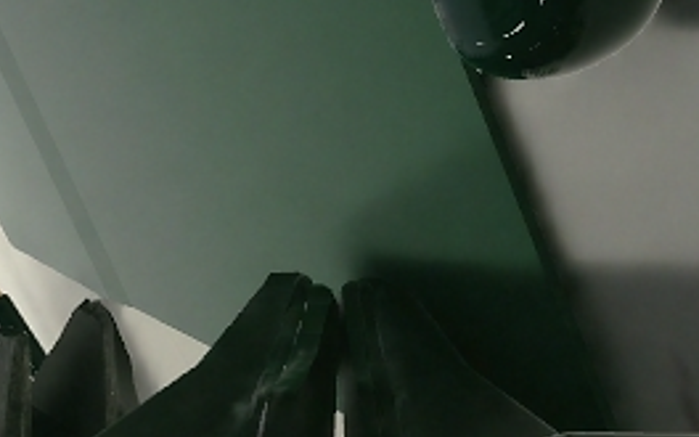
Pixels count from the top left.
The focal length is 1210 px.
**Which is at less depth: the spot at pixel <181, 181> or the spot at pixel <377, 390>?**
the spot at pixel <377, 390>

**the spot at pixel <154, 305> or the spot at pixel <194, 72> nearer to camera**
the spot at pixel <194, 72>

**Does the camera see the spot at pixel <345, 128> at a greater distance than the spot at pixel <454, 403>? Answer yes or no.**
yes

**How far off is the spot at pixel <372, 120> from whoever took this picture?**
12.4 centimeters

